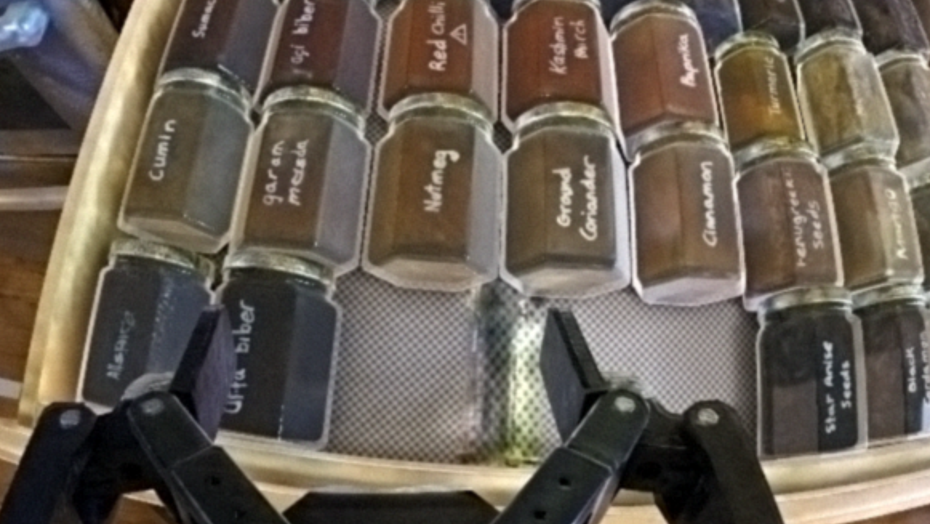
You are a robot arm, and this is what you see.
**Let me know the length of the spice jar at pixel x=442, y=245. [inches] Number only.**
4.3

**Does the spice jar at pixel x=442, y=245 measure less than 2 inches from side to side?**
nope

**Quick one: depth of the spice jar at pixel x=442, y=245 (inches)? Number only.**
12.2

